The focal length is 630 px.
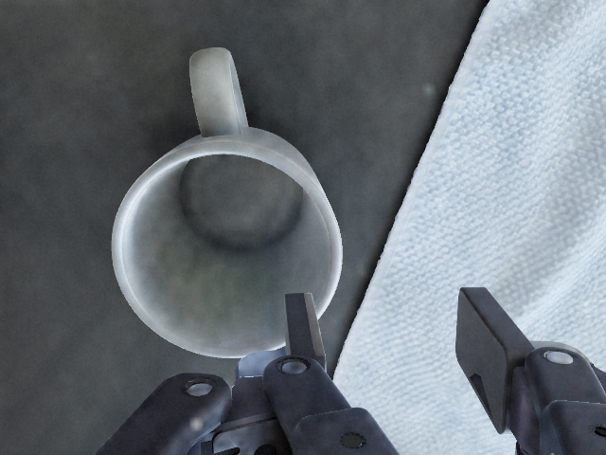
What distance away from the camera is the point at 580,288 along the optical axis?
36.2 centimetres

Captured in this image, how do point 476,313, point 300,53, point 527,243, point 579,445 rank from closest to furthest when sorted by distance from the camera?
point 579,445
point 476,313
point 300,53
point 527,243

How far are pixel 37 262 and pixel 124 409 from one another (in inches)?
4.14

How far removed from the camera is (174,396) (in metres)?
0.111

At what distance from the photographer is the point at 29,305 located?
14.34 inches

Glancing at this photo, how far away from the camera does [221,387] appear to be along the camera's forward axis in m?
0.114

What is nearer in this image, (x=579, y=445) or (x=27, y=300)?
(x=579, y=445)

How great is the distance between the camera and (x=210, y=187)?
1.105 ft

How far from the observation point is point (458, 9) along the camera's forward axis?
32.0 cm

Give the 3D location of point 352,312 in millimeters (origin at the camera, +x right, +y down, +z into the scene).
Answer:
(29, 50, 369)

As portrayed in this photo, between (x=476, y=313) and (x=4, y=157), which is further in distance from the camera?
(x=4, y=157)

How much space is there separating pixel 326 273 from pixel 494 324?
0.116 meters

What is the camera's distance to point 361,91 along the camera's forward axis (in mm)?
331

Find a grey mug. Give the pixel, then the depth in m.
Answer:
(235,214), 0.341 m

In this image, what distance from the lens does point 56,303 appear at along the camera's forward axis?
0.364 m

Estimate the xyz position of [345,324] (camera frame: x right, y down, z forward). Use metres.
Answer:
(0.025, 0.058, 0.371)

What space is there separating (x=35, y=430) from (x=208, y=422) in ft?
1.089

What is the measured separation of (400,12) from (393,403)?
22.6cm
